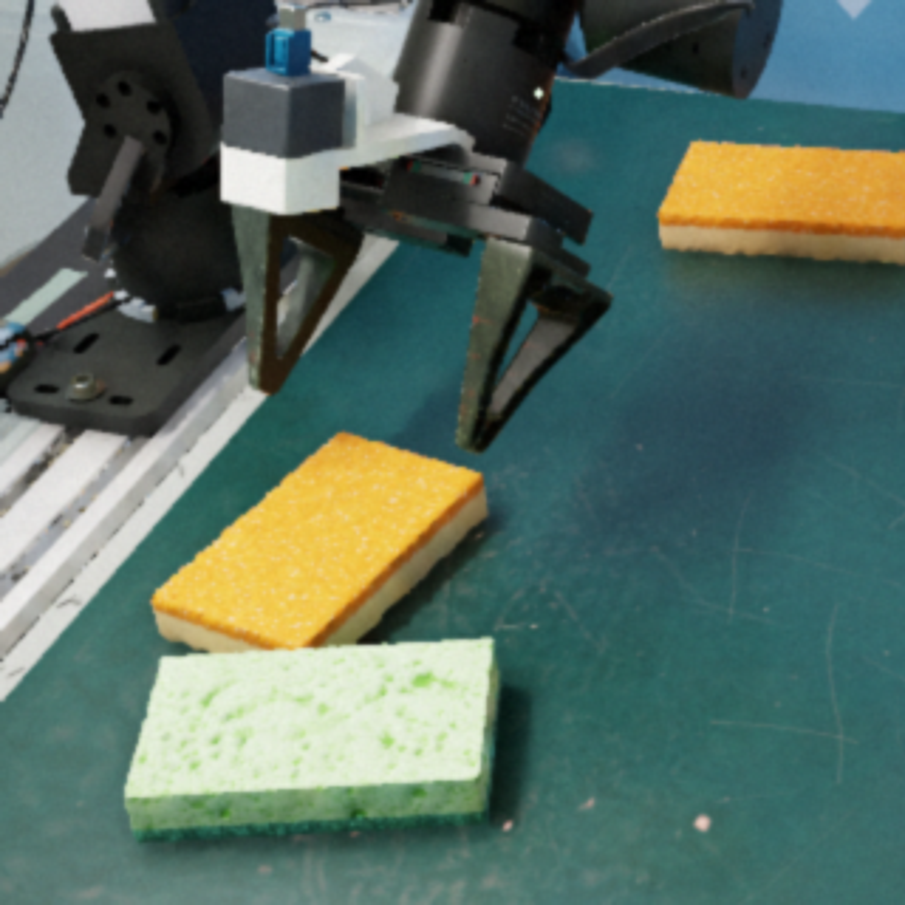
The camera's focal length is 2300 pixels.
### Taking depth into account, what's the distance between the orange cleaning sponge at (354, 493) and the green cleaning sponge at (425, 722), in m? Number only.
0.136

### Length of the green cleaning sponge at (425, 722) (longest side), in m? Number only.
0.117

